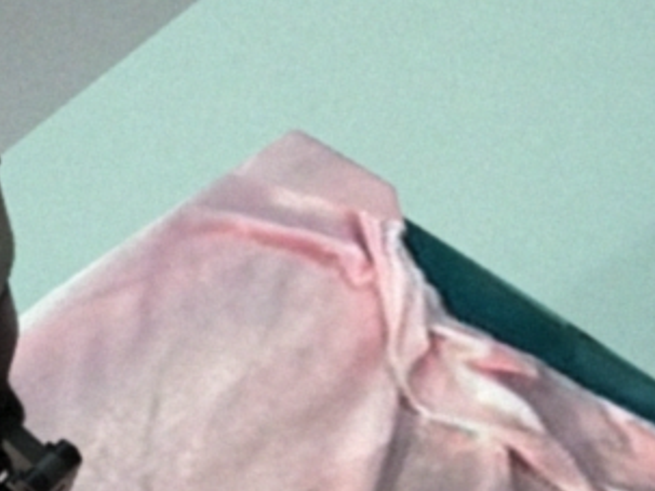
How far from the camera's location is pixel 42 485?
86.5 cm

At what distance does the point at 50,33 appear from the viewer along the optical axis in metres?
2.672

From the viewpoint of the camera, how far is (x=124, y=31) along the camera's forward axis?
266.4cm

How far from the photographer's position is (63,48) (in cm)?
265.2

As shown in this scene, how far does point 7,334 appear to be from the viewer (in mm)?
856

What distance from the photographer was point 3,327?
85.0 cm

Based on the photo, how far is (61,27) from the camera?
2.678m
